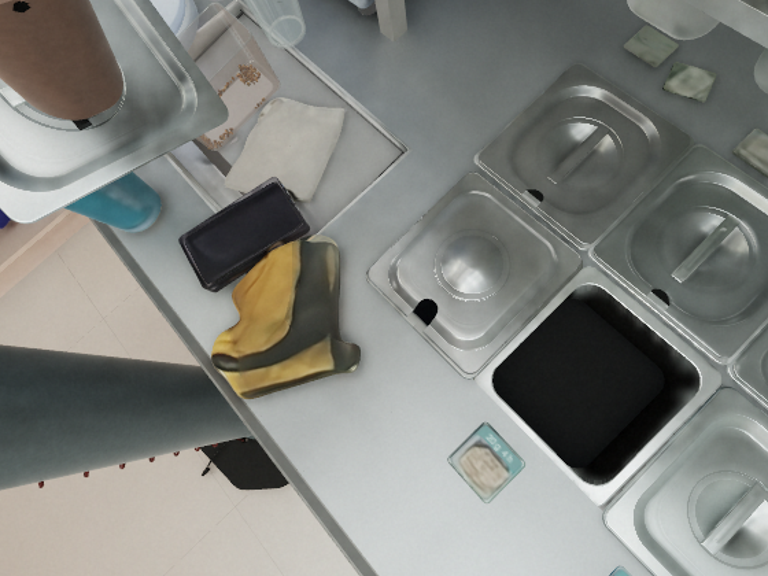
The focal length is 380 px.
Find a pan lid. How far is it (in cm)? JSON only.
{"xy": [720, 244], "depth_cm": 39.4}
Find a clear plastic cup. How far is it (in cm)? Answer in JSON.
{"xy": [281, 25], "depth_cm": 46.4}
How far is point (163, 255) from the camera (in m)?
0.45
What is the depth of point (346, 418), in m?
0.38
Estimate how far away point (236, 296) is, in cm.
41.1
